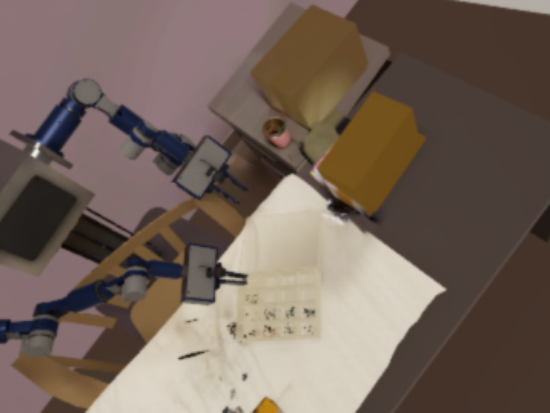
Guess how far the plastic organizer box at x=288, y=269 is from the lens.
1.45m
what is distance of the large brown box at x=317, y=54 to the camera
1.52m
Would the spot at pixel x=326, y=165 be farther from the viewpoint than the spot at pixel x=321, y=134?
No
